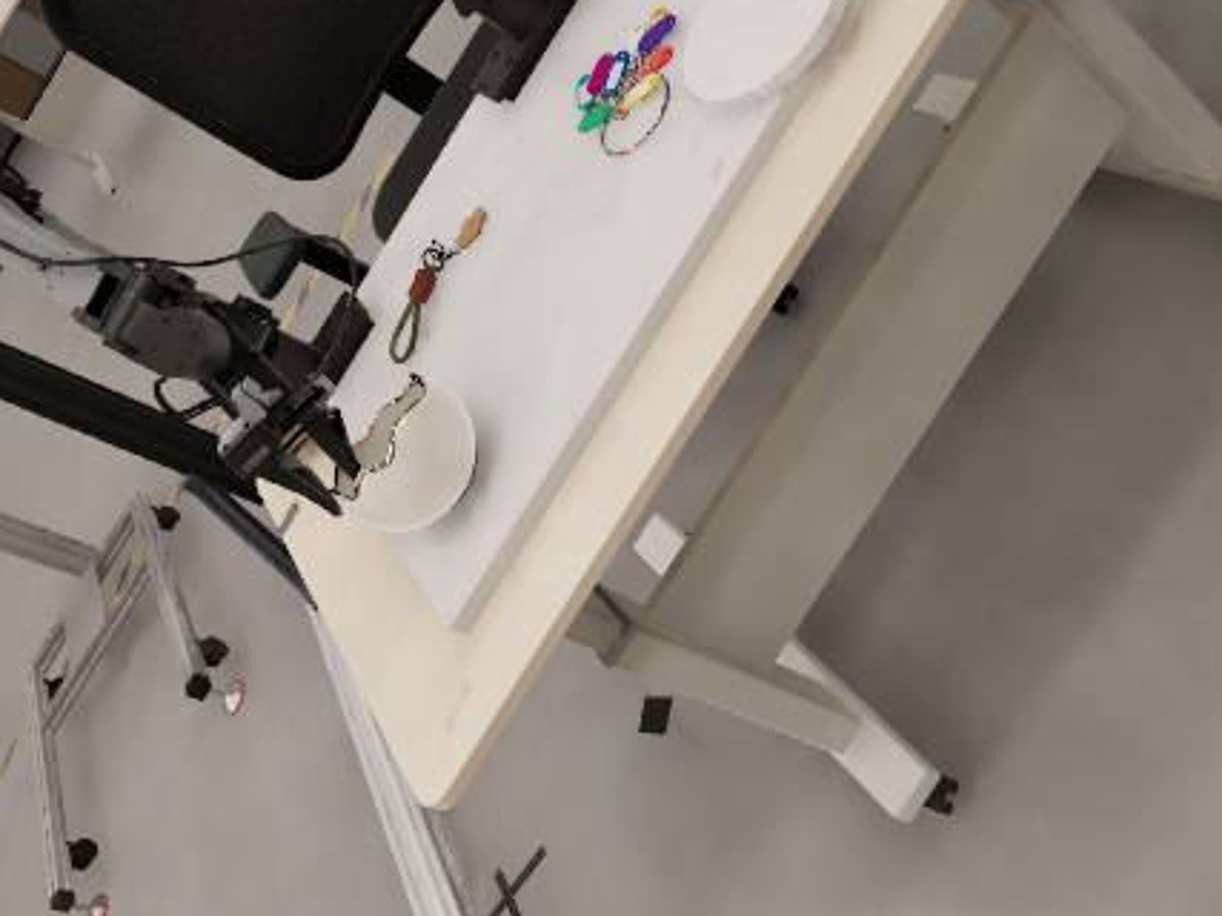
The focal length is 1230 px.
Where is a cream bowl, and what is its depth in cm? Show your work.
Position in the image: (422, 476)
Edges: (365, 523), (461, 403)
Size in the image = √((461 - 365)² + (523 - 403)²) = 154 px
True size ≈ 12.7 cm
Depth = focal length · true size / size in the image = 1230 · 12.7 / 154 = 101.4 cm
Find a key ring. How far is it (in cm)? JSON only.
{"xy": [605, 72], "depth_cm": 117.9}
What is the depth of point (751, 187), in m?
0.975
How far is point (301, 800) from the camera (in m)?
2.192
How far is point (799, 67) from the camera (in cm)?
95.1
